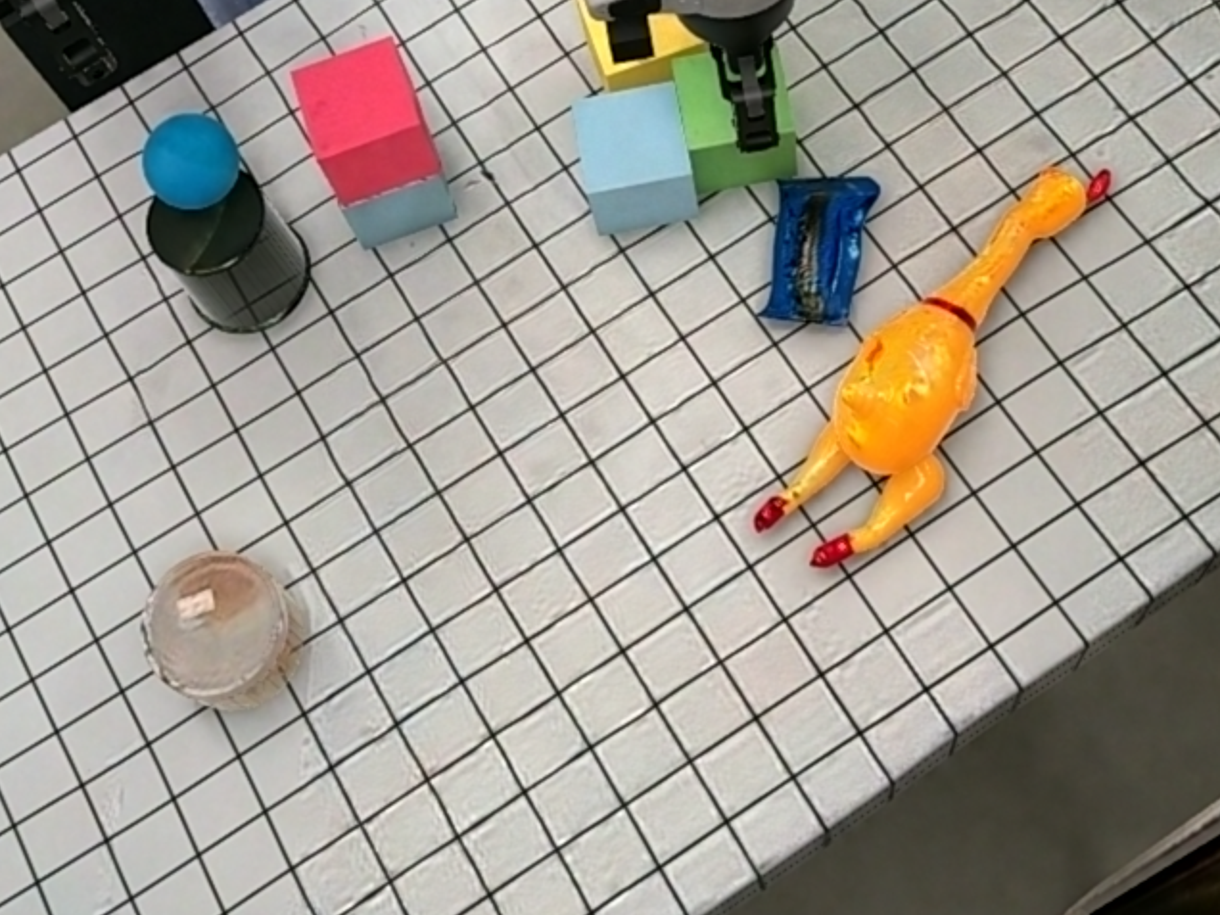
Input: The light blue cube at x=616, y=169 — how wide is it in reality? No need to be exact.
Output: About 0.07 m across.
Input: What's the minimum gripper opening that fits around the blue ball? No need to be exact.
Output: 0.06 m
